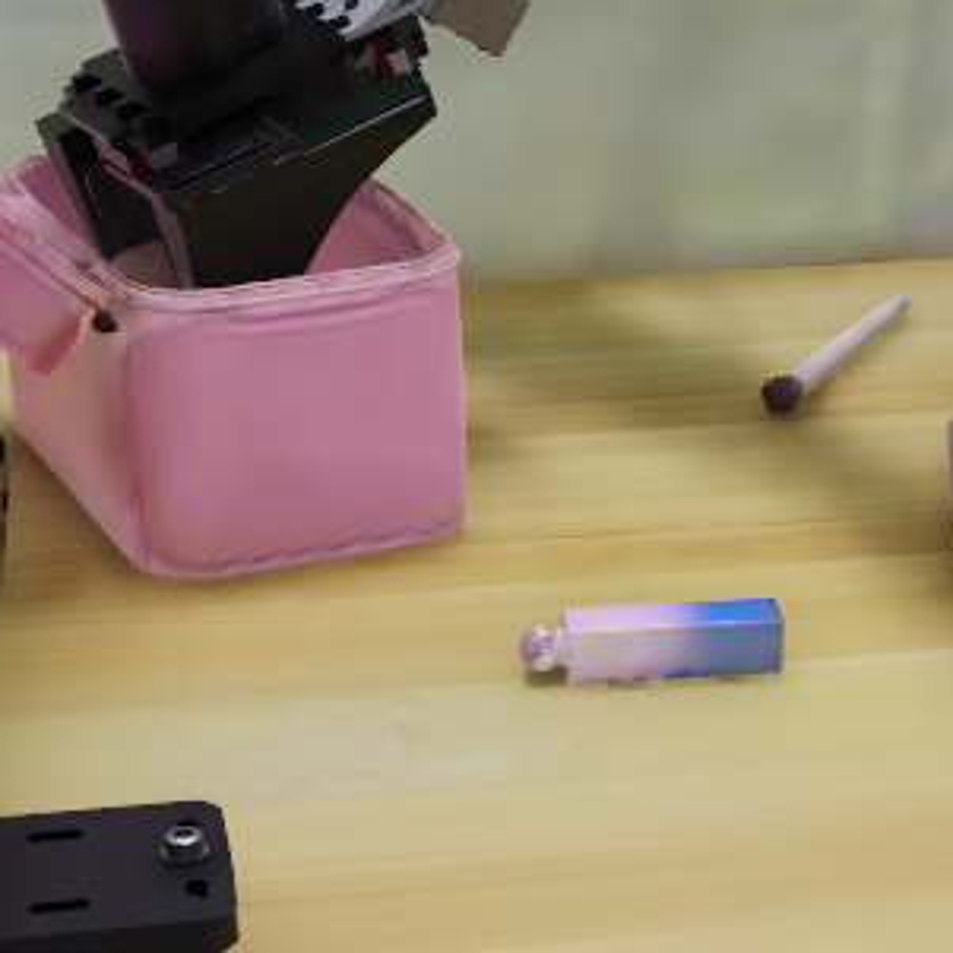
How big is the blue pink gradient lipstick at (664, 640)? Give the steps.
Actual size ≈ 8.3 cm
Opposite edges: (519, 649), (785, 634)
Size in the image = sqrt((785 - 519)^2 + (649 - 634)^2) = 266 px
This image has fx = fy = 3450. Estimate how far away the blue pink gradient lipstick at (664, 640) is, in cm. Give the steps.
Depth = focal length * actual size / size in the image = 3450 * 8.3 / 266 = 107.7 cm
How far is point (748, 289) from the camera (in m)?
1.452
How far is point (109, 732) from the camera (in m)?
1.041
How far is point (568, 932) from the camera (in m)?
0.928
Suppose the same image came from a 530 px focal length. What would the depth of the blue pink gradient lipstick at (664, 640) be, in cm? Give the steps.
Depth = focal length * actual size / size in the image = 530 * 8.3 / 266 = 16.5 cm
